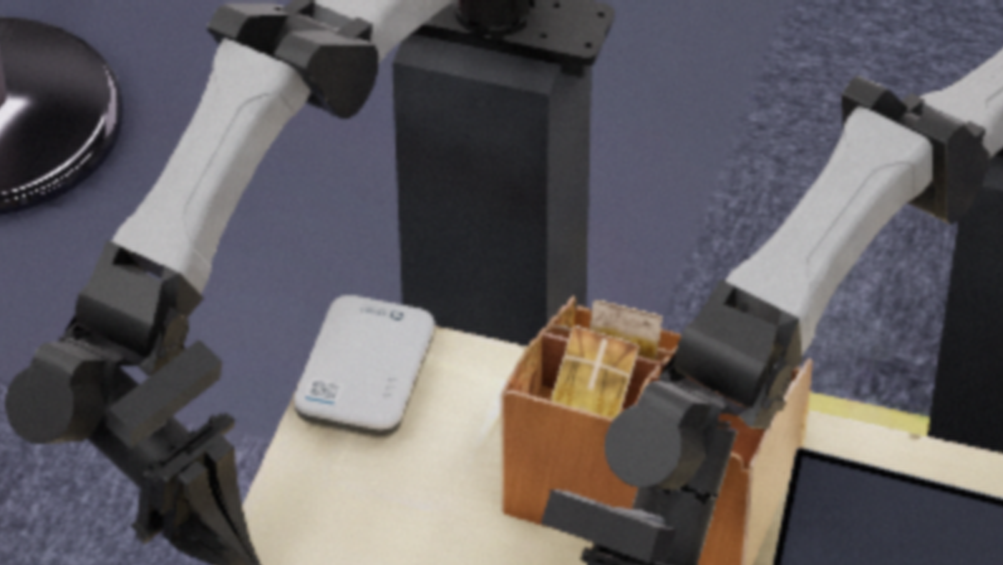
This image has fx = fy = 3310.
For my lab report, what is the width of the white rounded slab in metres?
0.09

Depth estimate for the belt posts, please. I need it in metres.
3.84

